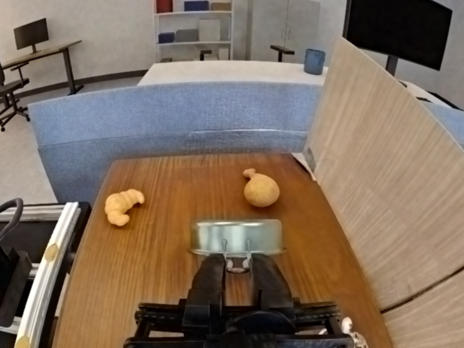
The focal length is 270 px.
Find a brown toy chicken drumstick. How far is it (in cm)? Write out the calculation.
Position in the image: (263, 196)
Opposite edges: (244, 188), (278, 186)
Span in pixels = √((278 - 244)² + (188 - 186)²) = 34 px
Actual span ≈ 4.4 cm
Depth = focal length · actual span / span in pixels = 270 · 4.4 / 34 = 34.9 cm
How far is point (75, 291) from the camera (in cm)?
24.9
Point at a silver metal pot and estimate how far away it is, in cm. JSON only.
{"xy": [246, 231], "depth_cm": 21.8}
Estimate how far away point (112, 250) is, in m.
0.298
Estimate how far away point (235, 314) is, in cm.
11.9
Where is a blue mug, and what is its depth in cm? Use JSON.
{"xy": [317, 57], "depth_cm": 87.2}
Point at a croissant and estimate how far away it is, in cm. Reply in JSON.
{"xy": [128, 198], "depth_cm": 34.0}
